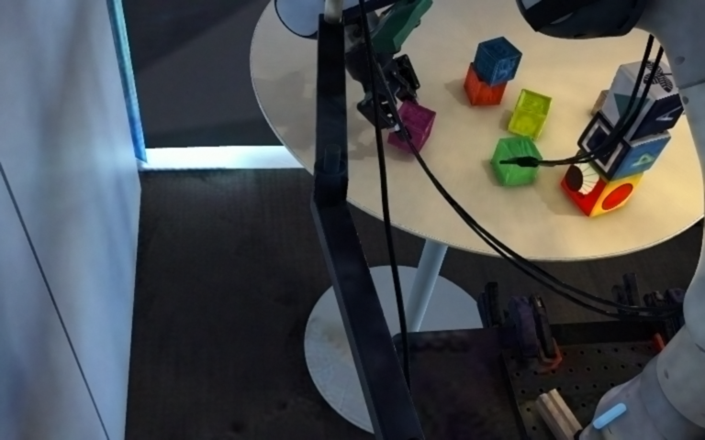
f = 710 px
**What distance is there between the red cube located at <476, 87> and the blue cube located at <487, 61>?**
Somewhere around 5.1 cm.

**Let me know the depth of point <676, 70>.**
59.9 cm, roughly.

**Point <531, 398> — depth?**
92.7 cm from the camera.

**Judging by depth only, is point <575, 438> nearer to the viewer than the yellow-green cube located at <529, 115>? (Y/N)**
Y

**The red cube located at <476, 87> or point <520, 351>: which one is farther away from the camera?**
The red cube located at <476, 87> is further away.

